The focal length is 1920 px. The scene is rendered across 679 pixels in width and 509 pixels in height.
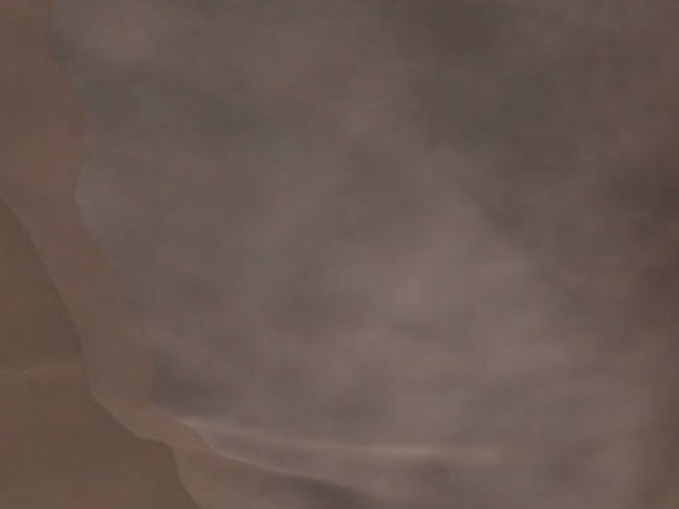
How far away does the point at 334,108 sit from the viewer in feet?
0.261

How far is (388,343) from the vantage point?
3.59 inches

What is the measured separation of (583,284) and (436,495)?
2.1cm

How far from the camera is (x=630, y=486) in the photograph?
0.339 feet

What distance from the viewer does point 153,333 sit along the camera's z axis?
0.096 meters

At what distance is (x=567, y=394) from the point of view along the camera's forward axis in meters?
0.097

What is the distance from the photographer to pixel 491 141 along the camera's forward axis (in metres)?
0.080

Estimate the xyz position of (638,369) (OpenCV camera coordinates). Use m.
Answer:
(0.015, 0.006, 0.095)

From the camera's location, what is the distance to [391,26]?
7.6 cm

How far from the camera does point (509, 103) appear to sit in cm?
7.8

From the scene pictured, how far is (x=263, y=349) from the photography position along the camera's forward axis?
0.094 meters

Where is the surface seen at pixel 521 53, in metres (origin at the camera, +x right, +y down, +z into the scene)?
(0.007, -0.008, 0.075)

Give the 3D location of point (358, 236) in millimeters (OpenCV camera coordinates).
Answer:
(1, -1, 85)
